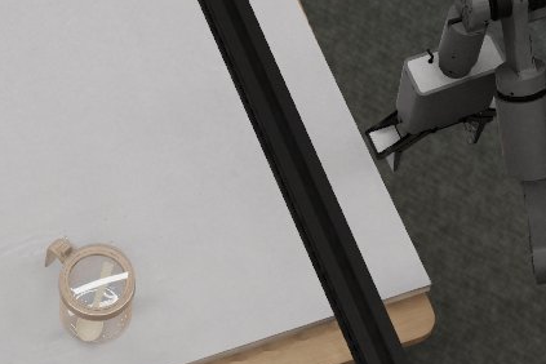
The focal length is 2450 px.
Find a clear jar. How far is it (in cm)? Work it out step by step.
Location: (101, 303)
Endpoints: (59, 297), (135, 274)
Size in the image = √((135 − 59)² + (297 − 274)²) = 79 px
Actual size ≈ 8.5 cm
Distance from the camera = focal length × actual size ÷ size in the image = 2450 × 8.5 ÷ 79 = 263.6 cm
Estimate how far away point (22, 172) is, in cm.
273.0
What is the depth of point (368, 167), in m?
2.761
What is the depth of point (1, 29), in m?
2.805
